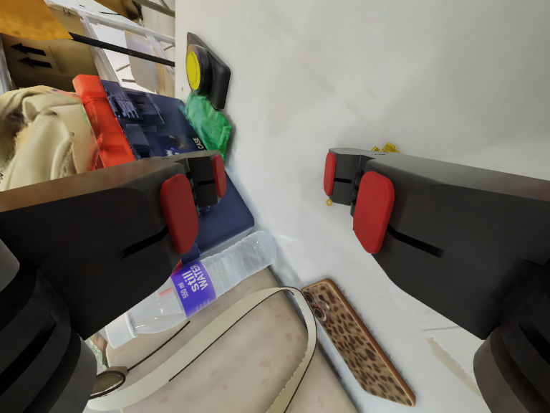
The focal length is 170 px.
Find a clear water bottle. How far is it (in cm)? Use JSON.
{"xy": [189, 282], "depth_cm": 20.9}
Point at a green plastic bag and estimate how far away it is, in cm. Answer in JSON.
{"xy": [210, 127], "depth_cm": 29.3}
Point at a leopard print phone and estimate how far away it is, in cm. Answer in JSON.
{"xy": [325, 309], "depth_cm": 23.7}
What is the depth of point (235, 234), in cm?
29.5
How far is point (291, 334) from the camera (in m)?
0.276
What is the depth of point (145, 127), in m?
0.299
